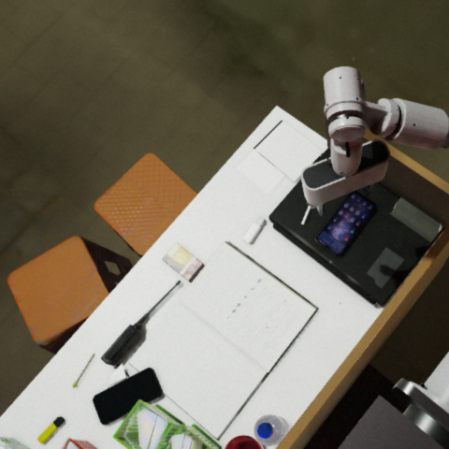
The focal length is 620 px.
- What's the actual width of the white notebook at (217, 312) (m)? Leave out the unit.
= 0.39
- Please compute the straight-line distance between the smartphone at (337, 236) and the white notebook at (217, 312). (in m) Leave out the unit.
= 0.35
